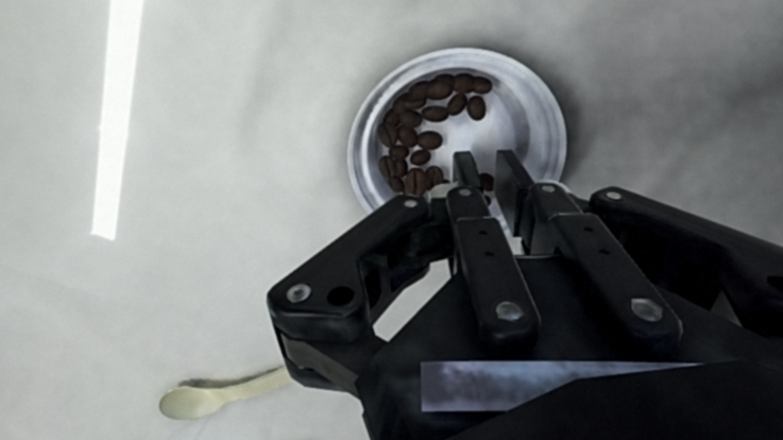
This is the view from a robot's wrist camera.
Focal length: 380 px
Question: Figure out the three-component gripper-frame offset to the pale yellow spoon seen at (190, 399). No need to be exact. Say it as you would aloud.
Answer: Left: twenty centimetres; down: twenty centimetres; forward: two centimetres.

